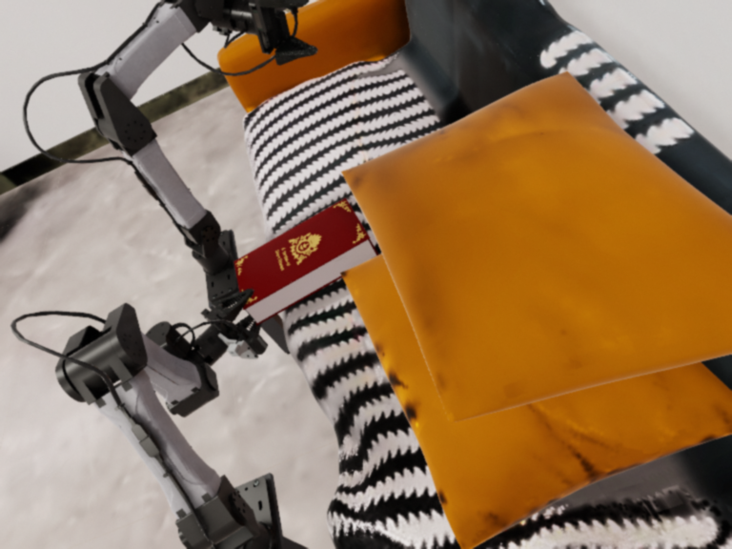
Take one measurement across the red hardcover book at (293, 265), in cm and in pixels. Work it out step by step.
Physical size ≈ 24.8 cm
Edge pixels: (252, 289), (363, 226)
Size in pixels = √((363 - 252)² + (289 - 226)²) = 128 px
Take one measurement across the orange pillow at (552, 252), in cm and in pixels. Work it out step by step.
Physical size ≈ 33.3 cm
Edge pixels: (408, 315), (697, 190)
Size in pixels = √((697 - 408)² + (315 - 190)²) = 315 px
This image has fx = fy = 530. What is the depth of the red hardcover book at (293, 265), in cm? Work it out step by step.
Depth = focal length × physical size / size in pixels = 530 × 24.8 / 128 = 102.7 cm
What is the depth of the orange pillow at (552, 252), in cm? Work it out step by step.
Depth = focal length × physical size / size in pixels = 530 × 33.3 / 315 = 56.0 cm
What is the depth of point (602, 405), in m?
0.637
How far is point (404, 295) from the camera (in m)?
0.579
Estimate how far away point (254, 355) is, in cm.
96.9
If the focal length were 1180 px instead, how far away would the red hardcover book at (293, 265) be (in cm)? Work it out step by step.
Depth = focal length × physical size / size in pixels = 1180 × 24.8 / 128 = 228.6 cm
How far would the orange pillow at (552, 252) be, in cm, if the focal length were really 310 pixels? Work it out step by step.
Depth = focal length × physical size / size in pixels = 310 × 33.3 / 315 = 32.8 cm
